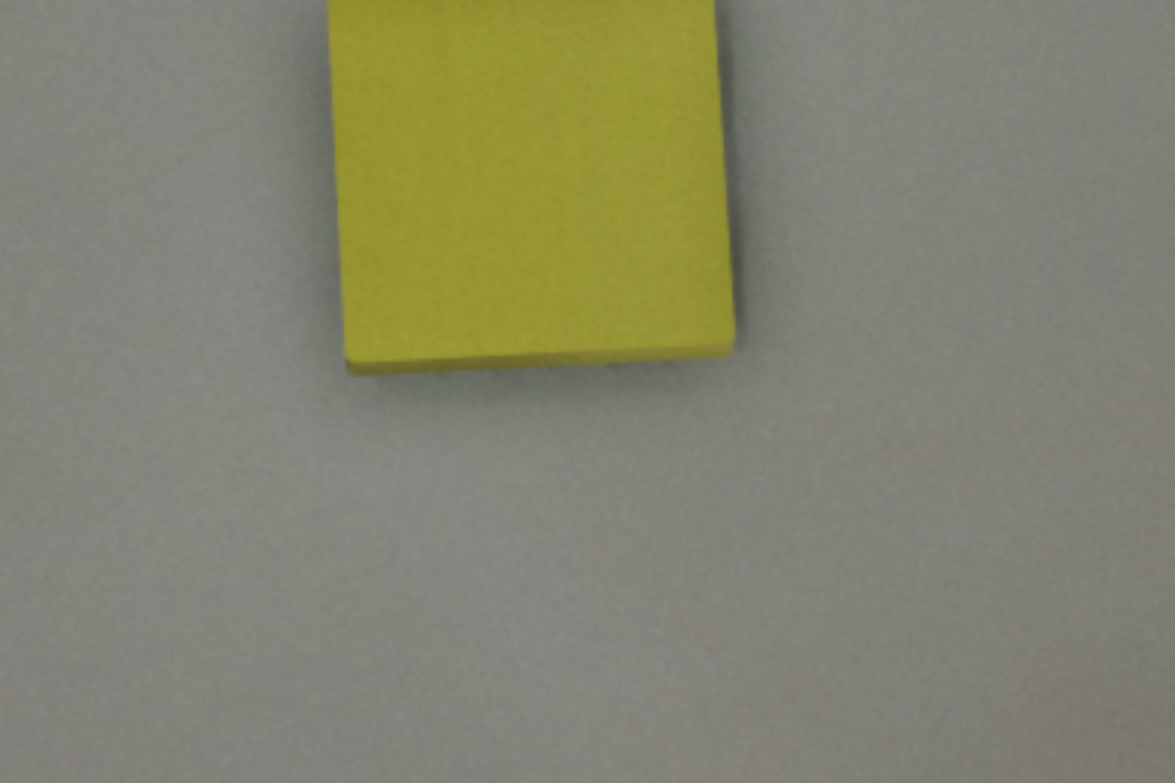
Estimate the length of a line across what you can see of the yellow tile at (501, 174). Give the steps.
True size ≈ 2.5 cm
Endpoints: (338, 183), (722, 163)
Size in pixels = √((722 - 338)² + (183 - 163)²) = 385 px
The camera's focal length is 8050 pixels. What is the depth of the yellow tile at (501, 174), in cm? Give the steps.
Distance = focal length · true size / size in pixels = 8050 · 2.5 / 385 = 52.3 cm
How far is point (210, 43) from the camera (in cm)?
53.2
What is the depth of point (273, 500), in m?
0.523
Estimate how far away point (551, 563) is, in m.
0.522
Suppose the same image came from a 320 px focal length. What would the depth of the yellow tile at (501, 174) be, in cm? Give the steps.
Distance = focal length · true size / size in pixels = 320 · 2.5 / 385 = 2.1 cm
